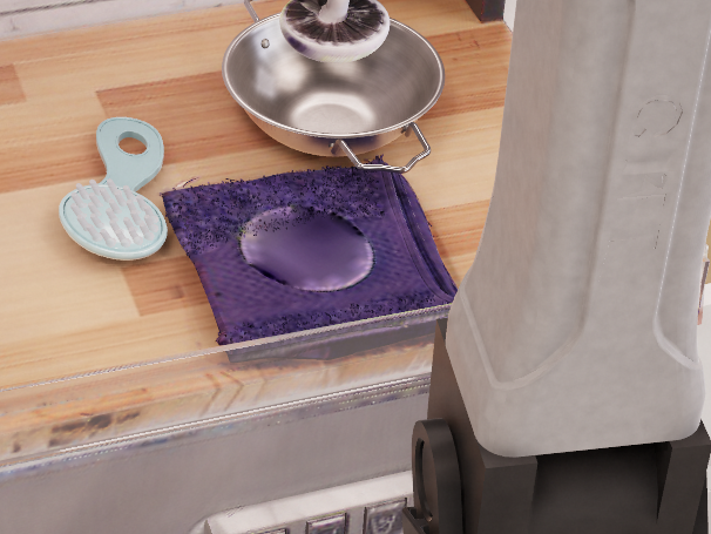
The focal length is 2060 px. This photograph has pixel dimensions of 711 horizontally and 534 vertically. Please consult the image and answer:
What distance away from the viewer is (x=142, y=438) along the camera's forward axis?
2.619 feet

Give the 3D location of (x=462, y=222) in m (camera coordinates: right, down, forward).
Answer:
(0.046, -0.019, 0.884)

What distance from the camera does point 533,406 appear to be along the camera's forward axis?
559 mm

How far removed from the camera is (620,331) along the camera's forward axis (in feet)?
1.792

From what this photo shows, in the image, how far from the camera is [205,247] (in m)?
0.849

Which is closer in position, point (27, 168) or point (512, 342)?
point (512, 342)

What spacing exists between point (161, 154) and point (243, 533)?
0.565 ft

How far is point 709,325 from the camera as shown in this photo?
88.3 cm

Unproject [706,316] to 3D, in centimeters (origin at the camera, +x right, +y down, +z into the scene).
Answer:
(15.0, 2.1, 87.8)

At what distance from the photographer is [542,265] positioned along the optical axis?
1.746ft

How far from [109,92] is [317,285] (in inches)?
6.66

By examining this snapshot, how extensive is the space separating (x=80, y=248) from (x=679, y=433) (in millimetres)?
353

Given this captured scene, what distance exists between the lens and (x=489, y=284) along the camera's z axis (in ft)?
1.874

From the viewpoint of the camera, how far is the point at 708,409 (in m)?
0.921

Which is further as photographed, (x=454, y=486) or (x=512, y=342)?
(x=454, y=486)

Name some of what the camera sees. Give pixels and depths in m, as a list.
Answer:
- round knobbed disc (364, 31): 0.883 m
- silver metal container (354, 122): 0.930 m
- light blue hairbrush (90, 223): 0.853 m

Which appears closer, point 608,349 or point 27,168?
point 608,349

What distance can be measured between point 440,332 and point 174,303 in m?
0.248
